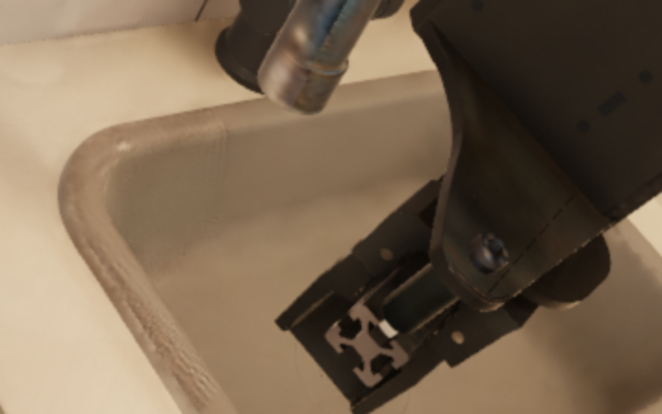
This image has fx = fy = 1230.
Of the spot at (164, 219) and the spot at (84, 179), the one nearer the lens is the spot at (84, 179).
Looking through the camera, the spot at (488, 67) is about 19.0 centimeters away.
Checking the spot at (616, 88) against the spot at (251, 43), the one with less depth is the spot at (616, 88).
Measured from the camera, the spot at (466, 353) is 19.3 centimeters away.
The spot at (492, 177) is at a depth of 17.9 centimeters.
